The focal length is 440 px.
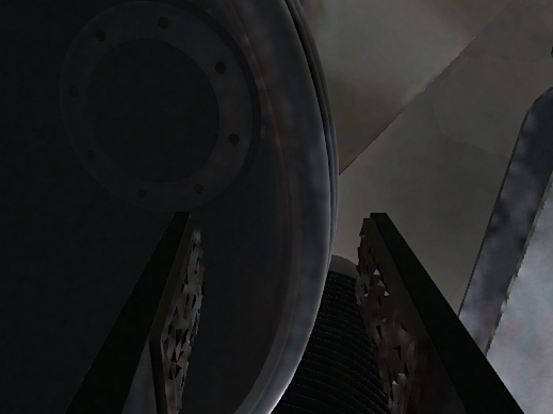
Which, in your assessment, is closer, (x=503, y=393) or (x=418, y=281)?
(x=503, y=393)

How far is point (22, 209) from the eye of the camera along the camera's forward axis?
31.5 cm

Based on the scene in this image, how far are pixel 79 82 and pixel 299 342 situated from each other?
0.280 m

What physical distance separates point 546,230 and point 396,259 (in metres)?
0.471

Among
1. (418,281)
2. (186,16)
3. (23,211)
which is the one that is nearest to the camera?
(418,281)

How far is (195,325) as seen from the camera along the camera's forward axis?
106 millimetres

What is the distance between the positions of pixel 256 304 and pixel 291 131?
3.52 inches

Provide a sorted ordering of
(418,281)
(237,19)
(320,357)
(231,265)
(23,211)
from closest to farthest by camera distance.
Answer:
(418,281), (237,19), (231,265), (23,211), (320,357)

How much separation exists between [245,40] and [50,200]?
27.5 centimetres

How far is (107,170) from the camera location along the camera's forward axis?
1.150 ft

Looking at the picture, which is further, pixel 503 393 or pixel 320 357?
pixel 320 357

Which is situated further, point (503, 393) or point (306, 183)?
point (306, 183)

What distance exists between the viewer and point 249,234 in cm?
25.0

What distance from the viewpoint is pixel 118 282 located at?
0.305m

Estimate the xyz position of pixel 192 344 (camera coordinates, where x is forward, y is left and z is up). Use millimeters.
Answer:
(102, 19, -31)

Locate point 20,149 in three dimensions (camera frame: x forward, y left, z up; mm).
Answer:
(322, 190, 43)

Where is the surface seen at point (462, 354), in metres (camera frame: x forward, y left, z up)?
(0.071, -0.029, -0.023)

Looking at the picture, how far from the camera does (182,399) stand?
200 mm

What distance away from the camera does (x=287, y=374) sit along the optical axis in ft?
0.475

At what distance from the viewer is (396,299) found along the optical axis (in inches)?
3.38

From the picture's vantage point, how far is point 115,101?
318 millimetres

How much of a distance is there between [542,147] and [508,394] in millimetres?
614
